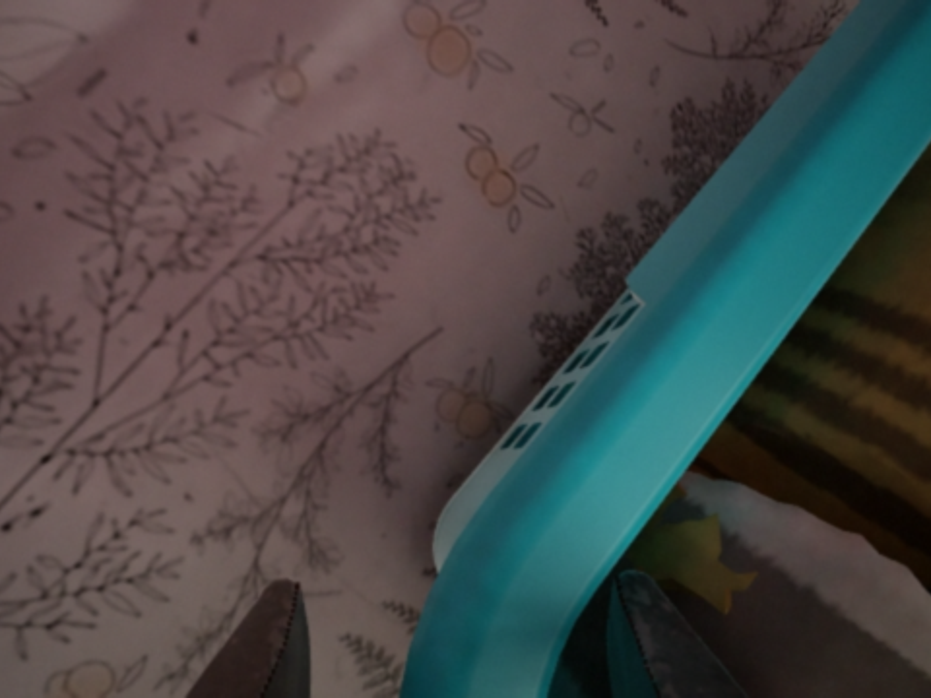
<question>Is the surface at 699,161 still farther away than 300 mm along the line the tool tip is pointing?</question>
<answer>nope</answer>
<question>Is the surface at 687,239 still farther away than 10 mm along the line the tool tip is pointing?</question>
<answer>yep</answer>
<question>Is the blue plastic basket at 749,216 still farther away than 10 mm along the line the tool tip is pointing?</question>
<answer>yep</answer>
